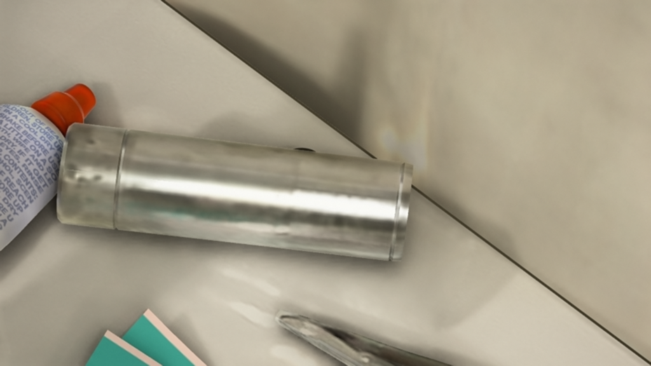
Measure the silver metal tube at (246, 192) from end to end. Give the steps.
Physical size ~ 8.1 cm
Edge pixels: (59, 171), (408, 211)
Apparent size = sqrt((408 - 59)**2 + (211 - 171)**2) = 351 px
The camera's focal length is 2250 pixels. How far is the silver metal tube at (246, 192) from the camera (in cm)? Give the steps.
Depth = focal length * physical size / apparent size = 2250 * 8.1 / 351 = 51.9 cm
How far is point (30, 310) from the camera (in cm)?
51.4
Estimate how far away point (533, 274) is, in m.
0.537
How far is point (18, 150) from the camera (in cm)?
52.6
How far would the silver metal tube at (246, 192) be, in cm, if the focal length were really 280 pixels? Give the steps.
Depth = focal length * physical size / apparent size = 280 * 8.1 / 351 = 6.5 cm
